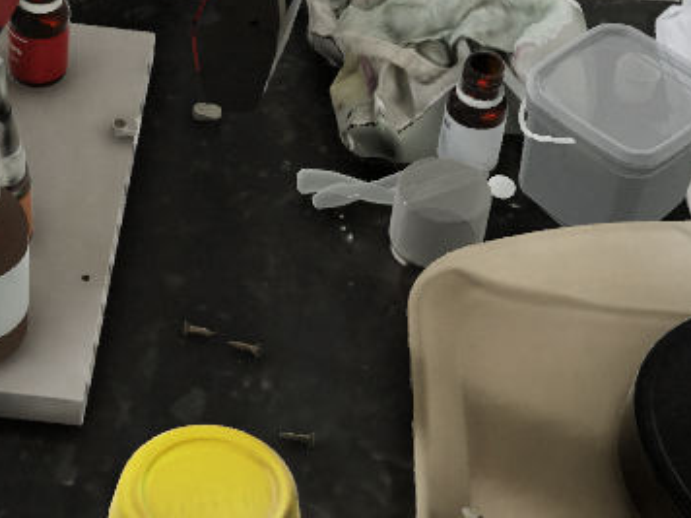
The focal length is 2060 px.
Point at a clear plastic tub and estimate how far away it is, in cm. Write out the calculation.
Pixel: (596, 179)
Edge pixels: (522, 153), (690, 178)
Span in pixels = sqrt((690 - 522)^2 + (178 - 153)^2) = 170 px
True span ≈ 8.6 cm
Distance = focal length * true span / span in pixels = 2060 * 8.6 / 170 = 104.2 cm
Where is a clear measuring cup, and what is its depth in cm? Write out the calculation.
Pixel: (441, 187)
Edge pixels: (394, 205), (486, 221)
Span in pixels = sqrt((486 - 394)^2 + (221 - 205)^2) = 93 px
True span ≈ 4.6 cm
Distance = focal length * true span / span in pixels = 2060 * 4.6 / 93 = 101.9 cm
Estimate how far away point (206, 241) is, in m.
1.034
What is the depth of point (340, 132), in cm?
108.4
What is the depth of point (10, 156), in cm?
95.5
